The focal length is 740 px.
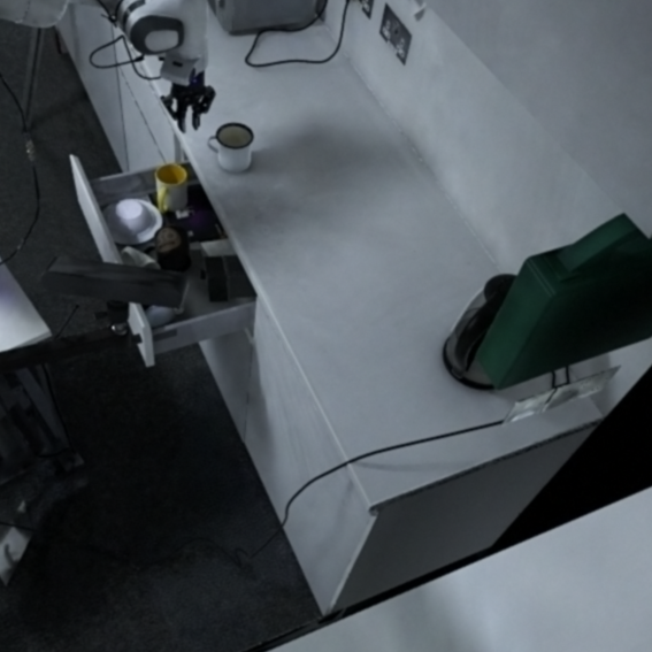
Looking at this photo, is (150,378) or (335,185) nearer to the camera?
(335,185)

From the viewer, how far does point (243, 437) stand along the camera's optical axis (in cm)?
232.7

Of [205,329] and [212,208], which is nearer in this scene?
[205,329]

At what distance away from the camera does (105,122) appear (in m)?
3.065

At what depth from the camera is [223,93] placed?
2124mm

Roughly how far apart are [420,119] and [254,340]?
726 millimetres

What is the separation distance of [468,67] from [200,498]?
1.453m

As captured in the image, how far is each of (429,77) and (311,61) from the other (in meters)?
0.444

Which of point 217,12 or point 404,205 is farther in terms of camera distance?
point 217,12

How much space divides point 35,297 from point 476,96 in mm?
1743

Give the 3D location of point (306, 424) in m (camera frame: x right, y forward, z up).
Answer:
(-0.045, 1.693, -0.229)

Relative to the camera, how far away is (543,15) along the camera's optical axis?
3.569 feet

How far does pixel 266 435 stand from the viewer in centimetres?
205.9

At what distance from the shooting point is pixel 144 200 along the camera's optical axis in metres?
2.113

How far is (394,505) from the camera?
148.0 centimetres

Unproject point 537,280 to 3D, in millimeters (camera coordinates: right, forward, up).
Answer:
(301, 1080, 63)

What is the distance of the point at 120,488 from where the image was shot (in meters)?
2.312

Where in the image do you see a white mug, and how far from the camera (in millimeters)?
(235, 150), 1882 millimeters
